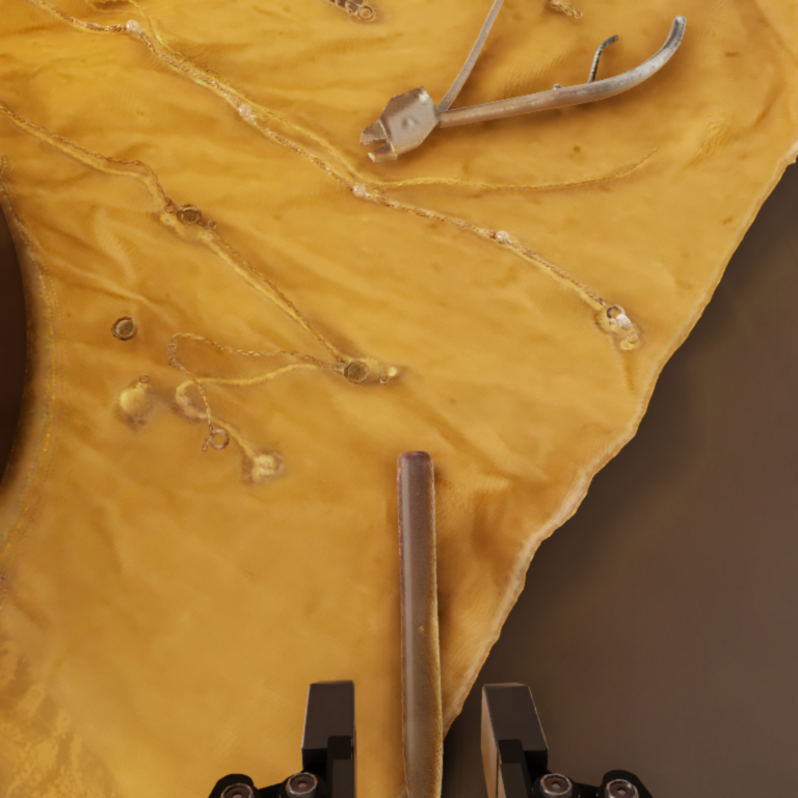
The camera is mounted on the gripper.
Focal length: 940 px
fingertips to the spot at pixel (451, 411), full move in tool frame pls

Go 0.012 metres to the right, 0.033 metres up and 0.070 metres forward.

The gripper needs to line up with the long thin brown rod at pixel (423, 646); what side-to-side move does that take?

That's 0.003 metres to the right.

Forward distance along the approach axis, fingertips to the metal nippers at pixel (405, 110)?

Roughly 0.112 metres.

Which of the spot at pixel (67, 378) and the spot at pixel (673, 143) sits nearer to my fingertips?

The spot at pixel (67, 378).

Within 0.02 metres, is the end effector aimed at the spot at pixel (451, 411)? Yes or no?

no

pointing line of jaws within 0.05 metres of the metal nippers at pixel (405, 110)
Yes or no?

no

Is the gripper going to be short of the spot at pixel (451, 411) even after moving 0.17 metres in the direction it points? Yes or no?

no

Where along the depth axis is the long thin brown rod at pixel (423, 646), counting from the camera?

It's about 0.206 metres away.

